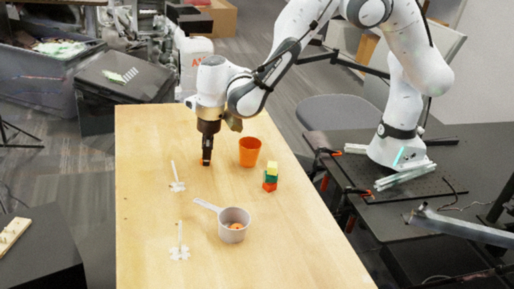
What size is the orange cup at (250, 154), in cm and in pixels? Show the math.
Physical size ~ 10.5 cm
Edge pixels: (250, 136), (250, 167)
Size in the image = 167 - 136 = 31 px
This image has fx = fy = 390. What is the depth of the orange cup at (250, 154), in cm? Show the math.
Distance from the camera = focal length * physical size / size in the image = 390 * 10.5 / 31 = 132.1 cm
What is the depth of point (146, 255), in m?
0.957
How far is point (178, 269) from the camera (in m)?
0.935
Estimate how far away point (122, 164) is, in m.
1.238
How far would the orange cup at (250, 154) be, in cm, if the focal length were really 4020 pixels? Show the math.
Distance from the camera = focal length * physical size / size in the image = 4020 * 10.5 / 31 = 1361.6 cm
